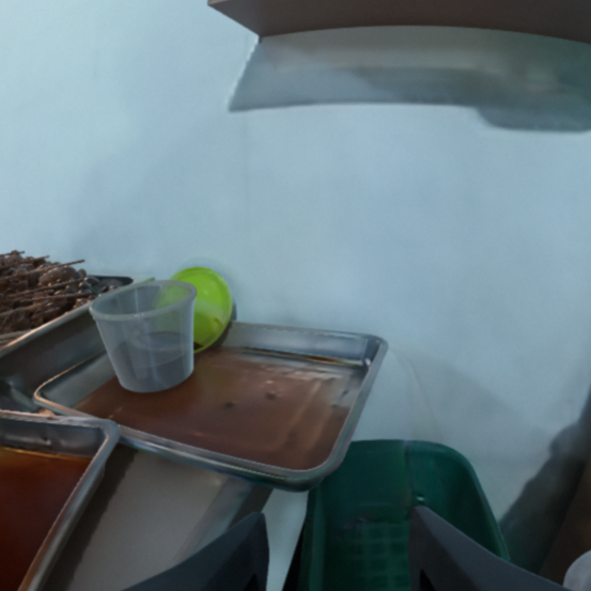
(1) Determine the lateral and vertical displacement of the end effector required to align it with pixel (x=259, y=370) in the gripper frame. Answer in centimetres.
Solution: left: 10.2 / down: 9.7
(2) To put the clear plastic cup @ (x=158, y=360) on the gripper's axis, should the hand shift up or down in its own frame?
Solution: down
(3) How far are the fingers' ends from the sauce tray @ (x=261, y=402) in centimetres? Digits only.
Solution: 36.1
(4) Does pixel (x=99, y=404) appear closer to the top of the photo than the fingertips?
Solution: yes
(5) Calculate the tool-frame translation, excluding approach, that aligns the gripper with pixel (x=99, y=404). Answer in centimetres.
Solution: left: 28.0 / down: 11.2
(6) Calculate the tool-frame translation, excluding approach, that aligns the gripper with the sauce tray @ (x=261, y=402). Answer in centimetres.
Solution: left: 8.6 / down: 10.9
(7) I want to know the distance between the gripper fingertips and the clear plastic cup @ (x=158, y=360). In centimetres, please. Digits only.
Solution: 40.3
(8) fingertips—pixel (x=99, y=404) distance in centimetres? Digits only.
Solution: 43.5
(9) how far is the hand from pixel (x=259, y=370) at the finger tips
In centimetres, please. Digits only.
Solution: 43.1
